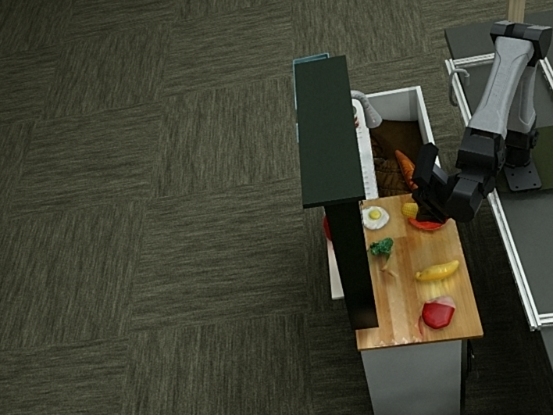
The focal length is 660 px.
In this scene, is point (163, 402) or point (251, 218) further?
point (251, 218)

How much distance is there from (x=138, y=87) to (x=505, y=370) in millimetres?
2023

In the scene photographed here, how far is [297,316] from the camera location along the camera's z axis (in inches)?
82.86

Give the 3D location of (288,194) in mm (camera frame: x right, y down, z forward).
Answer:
(45, -46, 2448)

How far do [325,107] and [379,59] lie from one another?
1721 millimetres

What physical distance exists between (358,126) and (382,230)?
0.365m

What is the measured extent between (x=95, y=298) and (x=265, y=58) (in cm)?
134.9

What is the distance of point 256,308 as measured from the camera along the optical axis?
84.91 inches

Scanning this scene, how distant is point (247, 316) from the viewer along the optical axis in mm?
2143

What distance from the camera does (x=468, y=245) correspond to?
2.152m

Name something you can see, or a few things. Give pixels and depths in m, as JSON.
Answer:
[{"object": "green broccoli", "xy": [376, 247], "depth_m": 1.488}, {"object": "gray faucet spout", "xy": [370, 119], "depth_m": 1.616}, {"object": "yellow banana", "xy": [426, 274], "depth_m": 1.425}, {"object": "toy fried egg", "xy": [379, 216], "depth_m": 1.572}]

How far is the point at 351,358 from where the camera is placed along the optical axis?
6.484 ft

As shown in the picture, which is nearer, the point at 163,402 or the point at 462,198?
the point at 462,198

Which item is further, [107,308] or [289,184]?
[289,184]

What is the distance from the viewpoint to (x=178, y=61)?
3135mm

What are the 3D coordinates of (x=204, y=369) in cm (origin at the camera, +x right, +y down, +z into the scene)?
(-22.4, 50.1, 205.1)

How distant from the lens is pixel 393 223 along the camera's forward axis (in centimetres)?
156.3

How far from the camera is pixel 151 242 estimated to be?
95.76 inches
